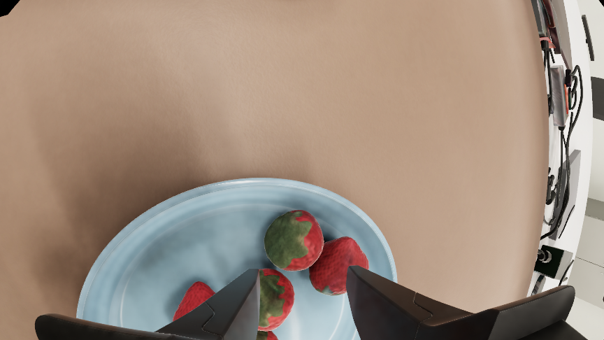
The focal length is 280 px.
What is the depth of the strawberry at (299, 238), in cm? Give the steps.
True size ≈ 3.0 cm
Endpoints: (267, 255), (320, 228)
Size in pixels = √((320 - 267)² + (255 - 228)²) = 59 px
Depth = focal length · true size / size in pixels = 280 · 3.0 / 59 = 14.2 cm
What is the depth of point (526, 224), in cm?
33.1
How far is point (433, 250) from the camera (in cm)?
23.2
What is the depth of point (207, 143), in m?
0.139
